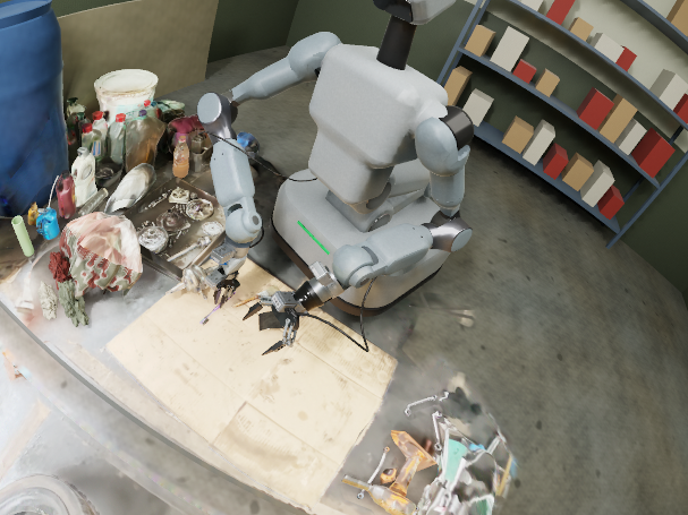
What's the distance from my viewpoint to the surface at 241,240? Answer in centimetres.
98.9
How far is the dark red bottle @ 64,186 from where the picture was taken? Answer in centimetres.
109.8
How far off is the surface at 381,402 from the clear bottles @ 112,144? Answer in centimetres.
144.3
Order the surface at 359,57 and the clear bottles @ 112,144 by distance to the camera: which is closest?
surface at 359,57
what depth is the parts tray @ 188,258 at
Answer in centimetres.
124.7
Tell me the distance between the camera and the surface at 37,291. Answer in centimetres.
94.7
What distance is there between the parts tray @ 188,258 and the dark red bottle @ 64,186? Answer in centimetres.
56.7
